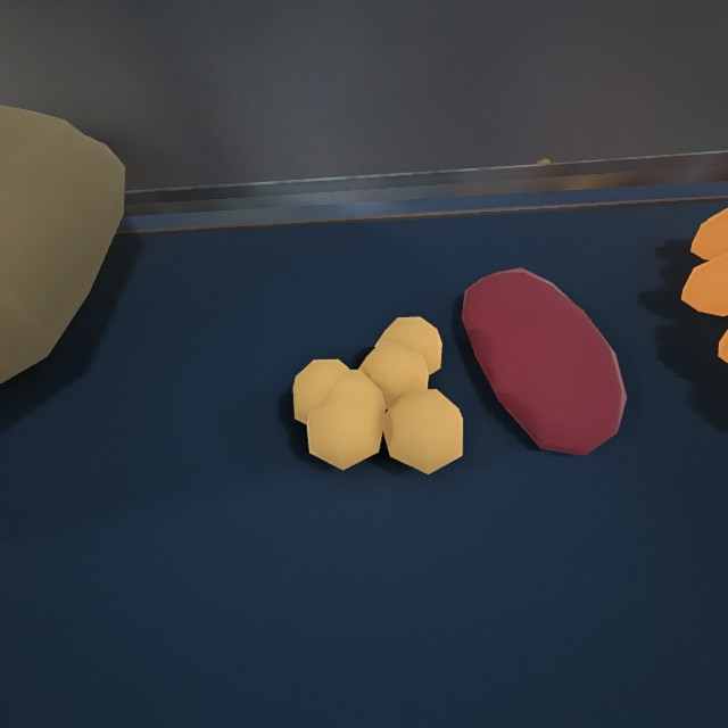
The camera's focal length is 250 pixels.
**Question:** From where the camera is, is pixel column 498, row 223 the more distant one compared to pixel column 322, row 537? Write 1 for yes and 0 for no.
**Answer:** 1

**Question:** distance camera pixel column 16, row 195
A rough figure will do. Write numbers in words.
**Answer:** Three inches

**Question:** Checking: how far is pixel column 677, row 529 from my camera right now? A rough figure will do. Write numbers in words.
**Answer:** Three inches

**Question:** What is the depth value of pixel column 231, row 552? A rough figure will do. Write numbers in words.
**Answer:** Three inches

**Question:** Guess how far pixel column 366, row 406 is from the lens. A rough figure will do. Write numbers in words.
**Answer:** Three inches

